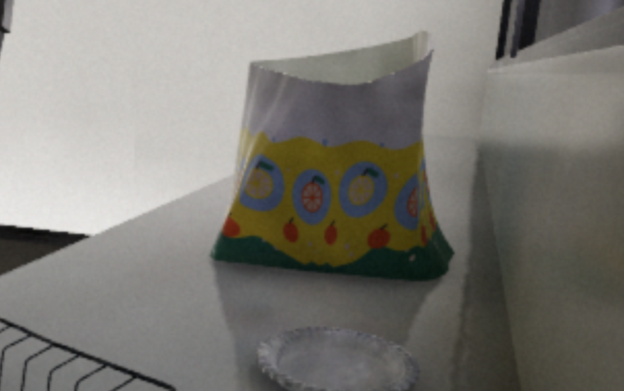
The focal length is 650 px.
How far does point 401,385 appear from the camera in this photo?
562 millimetres

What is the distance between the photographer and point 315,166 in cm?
86.2

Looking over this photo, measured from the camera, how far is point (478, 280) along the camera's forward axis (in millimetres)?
953

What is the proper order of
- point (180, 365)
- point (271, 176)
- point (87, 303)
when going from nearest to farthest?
point (180, 365) → point (87, 303) → point (271, 176)

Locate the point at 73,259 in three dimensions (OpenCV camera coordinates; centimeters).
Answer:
(-35.2, 9.6, 93.4)

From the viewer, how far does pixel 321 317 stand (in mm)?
769

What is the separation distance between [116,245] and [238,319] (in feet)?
1.20

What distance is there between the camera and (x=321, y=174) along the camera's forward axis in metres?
0.86

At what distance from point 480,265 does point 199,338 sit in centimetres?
51.3

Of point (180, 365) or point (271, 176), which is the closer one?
point (180, 365)

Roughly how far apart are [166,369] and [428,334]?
0.993 ft

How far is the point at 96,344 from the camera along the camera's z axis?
0.65 metres

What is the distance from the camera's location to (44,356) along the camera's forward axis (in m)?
0.61

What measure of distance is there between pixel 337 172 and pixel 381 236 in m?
0.11

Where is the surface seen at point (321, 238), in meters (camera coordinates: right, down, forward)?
(0.012, 0.063, 0.902)

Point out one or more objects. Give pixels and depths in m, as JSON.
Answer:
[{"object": "scalloped plate", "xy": [325, 350], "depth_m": 0.661}, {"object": "printed bag", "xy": [298, 170], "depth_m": 0.868}]

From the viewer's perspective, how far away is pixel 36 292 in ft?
2.59

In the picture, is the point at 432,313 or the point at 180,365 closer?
the point at 180,365
